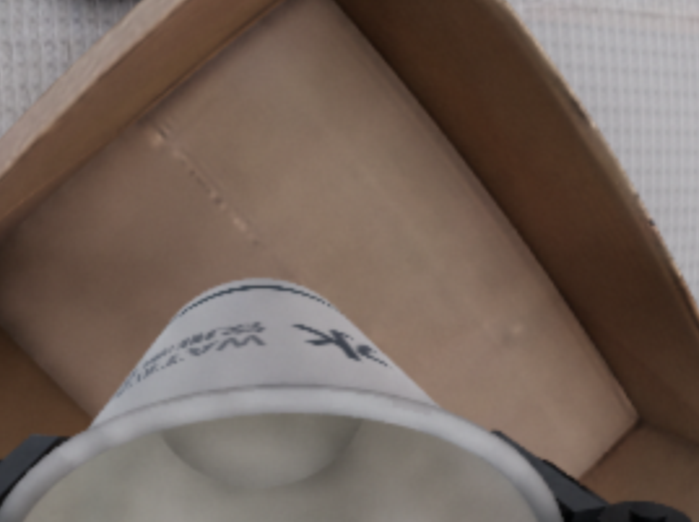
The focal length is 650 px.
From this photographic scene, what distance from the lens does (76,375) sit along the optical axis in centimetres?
30.9

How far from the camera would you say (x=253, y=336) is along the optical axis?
0.303ft

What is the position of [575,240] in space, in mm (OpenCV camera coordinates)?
(106, -10, 291)

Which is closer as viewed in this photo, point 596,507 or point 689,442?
point 596,507

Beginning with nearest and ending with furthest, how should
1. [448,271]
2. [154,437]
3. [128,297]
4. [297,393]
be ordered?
[297,393], [154,437], [128,297], [448,271]

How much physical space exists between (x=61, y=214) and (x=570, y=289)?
0.870ft

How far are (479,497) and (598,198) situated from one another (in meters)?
0.186

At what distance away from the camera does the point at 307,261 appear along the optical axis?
0.319 meters

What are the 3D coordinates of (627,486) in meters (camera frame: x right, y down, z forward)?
(0.171, 0.131, 0.348)

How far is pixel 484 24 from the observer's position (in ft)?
0.733

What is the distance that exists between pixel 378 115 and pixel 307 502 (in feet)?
0.696

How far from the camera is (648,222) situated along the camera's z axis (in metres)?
0.234

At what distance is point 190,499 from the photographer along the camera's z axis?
13.6 cm

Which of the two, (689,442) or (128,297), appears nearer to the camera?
(128,297)

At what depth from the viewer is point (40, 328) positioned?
30.1cm

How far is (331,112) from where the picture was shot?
0.307 metres

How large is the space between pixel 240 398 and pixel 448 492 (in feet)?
0.197

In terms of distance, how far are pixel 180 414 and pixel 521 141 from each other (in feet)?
0.770

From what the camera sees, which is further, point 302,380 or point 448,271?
point 448,271

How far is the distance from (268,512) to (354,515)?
0.023 meters

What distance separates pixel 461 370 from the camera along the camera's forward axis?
34.7 centimetres

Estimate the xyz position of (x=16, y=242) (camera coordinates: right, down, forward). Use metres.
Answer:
(-0.164, -0.010, 0.290)

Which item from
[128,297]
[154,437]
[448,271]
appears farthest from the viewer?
[448,271]
